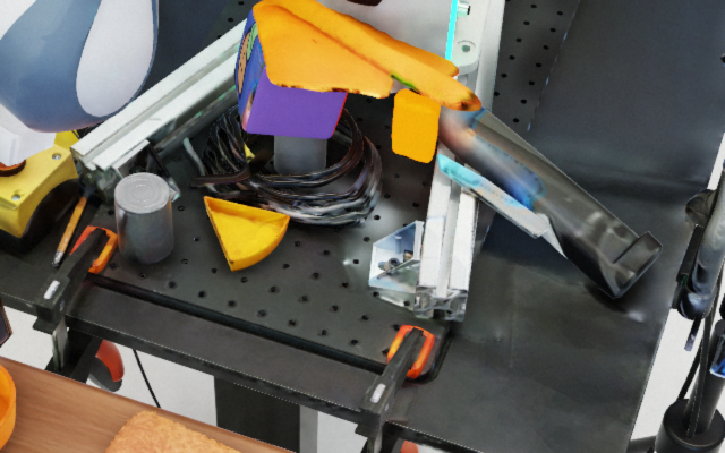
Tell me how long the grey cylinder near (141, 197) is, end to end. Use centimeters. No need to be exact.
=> Roughly 7 centimeters
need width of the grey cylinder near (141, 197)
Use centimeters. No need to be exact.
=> Roughly 4 centimeters
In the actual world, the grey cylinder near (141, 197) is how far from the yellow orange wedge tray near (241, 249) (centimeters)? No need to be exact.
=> Roughly 10 centimeters
